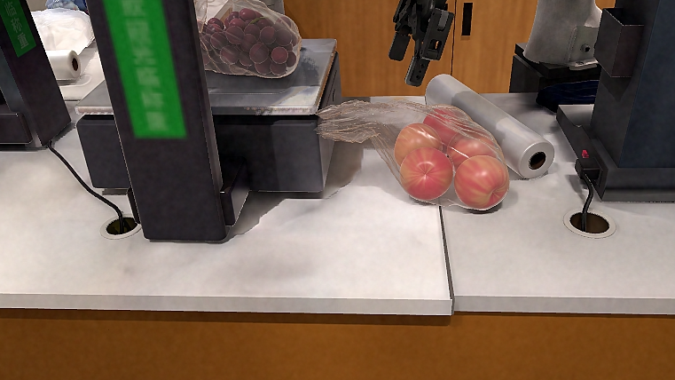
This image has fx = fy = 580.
(1) Do you think point [192, 129] or the black power cord located at [584, 176] is closer to the camera?
Solution: point [192, 129]
(2) Do you think point [341, 328] or the black cable located at [121, 225] is closer to the camera?
Solution: point [341, 328]
(3) Do you think point [105, 309] or point [529, 174] is closer to the camera?
Solution: point [105, 309]
(4) what is distance of point [66, 337] to the camera
In centimeters, please. Leave out the unit.
Solution: 78.9
(5) depth of point [369, 278]
In centimeters, please. Leave out the unit.
Solution: 72.6
(6) From where this photo was taken, how far away is point [33, 222] in centimeters? Leave out the unit.
Solution: 86.6
(7) Length of the straight line joining the black cable located at [121, 225] and point [105, 309] in centimeters? Leave out the unit.
Solution: 15.8
